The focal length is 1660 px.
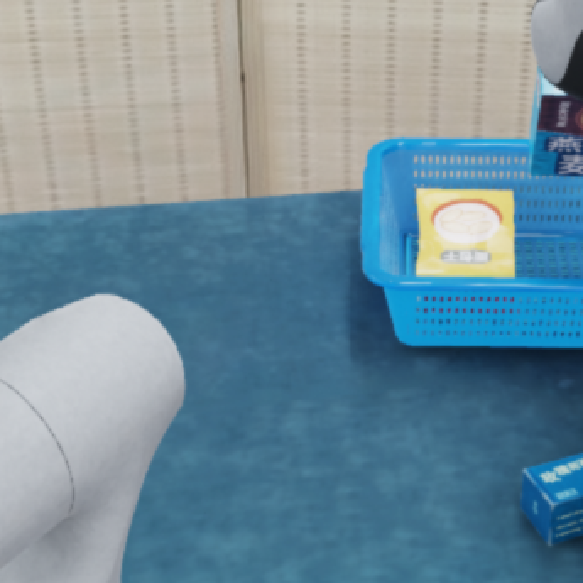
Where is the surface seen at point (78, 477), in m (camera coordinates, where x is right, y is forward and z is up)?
(-0.125, 0.990, -0.109)

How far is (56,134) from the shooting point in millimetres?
2467

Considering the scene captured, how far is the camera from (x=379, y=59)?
239.3 centimetres

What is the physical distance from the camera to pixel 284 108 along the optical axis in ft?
8.048

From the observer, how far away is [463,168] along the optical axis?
1760 mm

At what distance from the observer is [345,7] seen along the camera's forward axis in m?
2.347

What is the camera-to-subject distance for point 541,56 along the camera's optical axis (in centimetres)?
125.8

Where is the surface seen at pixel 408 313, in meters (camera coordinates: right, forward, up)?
(0.113, 1.603, -0.021)

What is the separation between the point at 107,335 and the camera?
1.021 meters

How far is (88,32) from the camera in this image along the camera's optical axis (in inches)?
93.36

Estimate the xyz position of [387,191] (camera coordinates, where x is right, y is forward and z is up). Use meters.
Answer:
(0.102, 1.753, 0.105)

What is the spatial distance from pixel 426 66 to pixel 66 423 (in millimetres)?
1504

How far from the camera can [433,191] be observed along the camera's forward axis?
173.8 centimetres
